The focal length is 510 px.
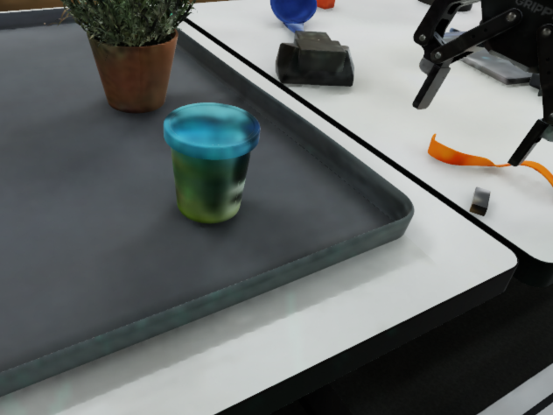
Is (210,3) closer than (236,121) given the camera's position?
No

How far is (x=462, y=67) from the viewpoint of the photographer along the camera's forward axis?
30.75 inches

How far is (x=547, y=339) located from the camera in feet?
4.544

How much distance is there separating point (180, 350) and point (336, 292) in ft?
0.379

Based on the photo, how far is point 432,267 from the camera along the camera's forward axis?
393mm

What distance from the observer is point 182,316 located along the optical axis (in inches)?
12.10

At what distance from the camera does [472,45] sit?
38.2 cm

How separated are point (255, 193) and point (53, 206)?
0.544ft

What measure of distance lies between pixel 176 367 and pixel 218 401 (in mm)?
32

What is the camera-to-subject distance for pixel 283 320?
0.334 metres

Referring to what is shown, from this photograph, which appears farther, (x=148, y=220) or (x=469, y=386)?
(x=469, y=386)

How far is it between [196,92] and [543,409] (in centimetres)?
47.7

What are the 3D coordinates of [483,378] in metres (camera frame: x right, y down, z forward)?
(0.482, 0.399, 1.260)

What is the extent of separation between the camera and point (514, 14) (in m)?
0.361

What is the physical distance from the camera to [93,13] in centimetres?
45.3

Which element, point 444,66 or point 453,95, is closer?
point 444,66

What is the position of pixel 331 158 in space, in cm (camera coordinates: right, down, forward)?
(5.1, -4.6, 48.2)
